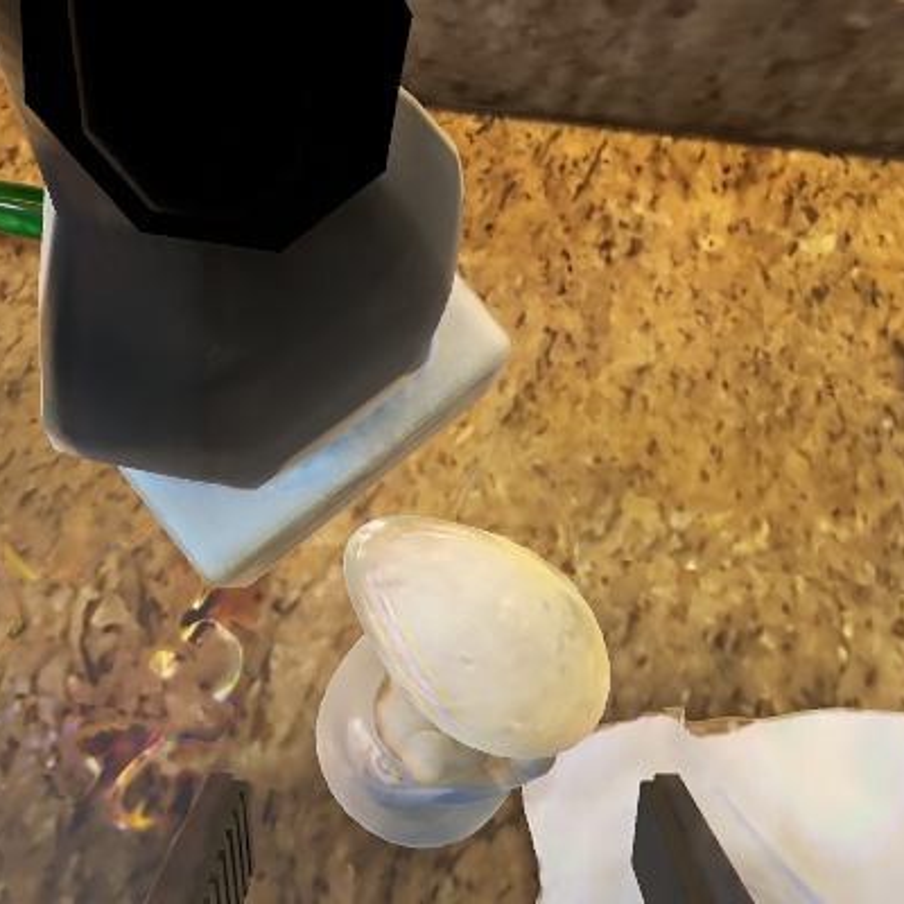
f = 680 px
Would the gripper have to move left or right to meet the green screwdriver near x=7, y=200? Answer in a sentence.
Relative to the gripper, the green screwdriver near x=7, y=200 is on the left.

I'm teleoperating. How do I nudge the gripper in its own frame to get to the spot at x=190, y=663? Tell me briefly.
You'd move 87 millimeters left, 40 millimeters down and 98 millimeters forward.

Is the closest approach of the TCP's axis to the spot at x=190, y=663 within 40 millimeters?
No

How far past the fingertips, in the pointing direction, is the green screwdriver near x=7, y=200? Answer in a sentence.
In the pointing direction, the distance still to close between the jaws and the green screwdriver near x=7, y=200 is 195 millimeters.

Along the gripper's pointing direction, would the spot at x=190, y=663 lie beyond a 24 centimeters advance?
No

